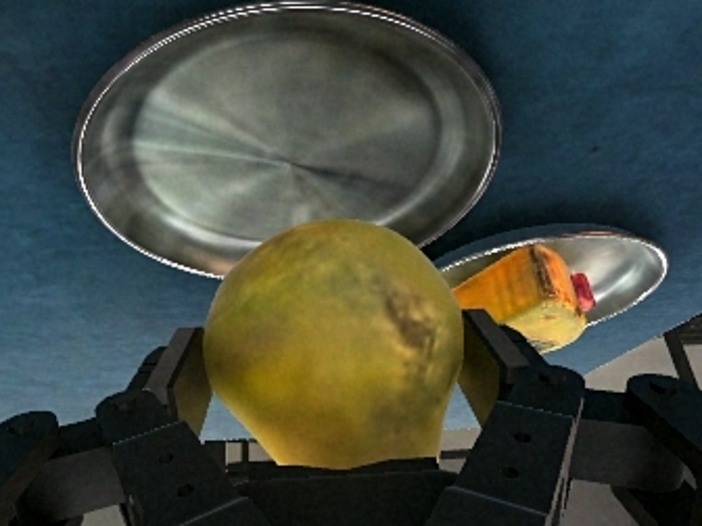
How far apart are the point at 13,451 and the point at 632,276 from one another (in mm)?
295

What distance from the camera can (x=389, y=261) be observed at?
133 mm

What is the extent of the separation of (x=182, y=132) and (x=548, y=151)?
13.0 centimetres

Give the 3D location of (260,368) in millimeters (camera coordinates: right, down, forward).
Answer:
(-22, 26, 127)

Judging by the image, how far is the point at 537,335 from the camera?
27.7 centimetres

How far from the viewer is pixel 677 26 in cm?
16.6

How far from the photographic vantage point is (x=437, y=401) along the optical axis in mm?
134

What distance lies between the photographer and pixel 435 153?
197 millimetres

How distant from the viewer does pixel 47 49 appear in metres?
0.143

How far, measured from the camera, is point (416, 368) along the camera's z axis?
0.128m

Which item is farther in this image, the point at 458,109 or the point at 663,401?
the point at 458,109

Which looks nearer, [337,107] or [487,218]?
[337,107]

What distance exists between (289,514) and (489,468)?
29 millimetres

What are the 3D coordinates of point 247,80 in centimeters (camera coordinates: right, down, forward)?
(-3.0, -5.2, 15.8)

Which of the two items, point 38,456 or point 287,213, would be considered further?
point 287,213

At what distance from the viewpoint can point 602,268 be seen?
295 millimetres

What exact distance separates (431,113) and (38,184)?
0.455 ft
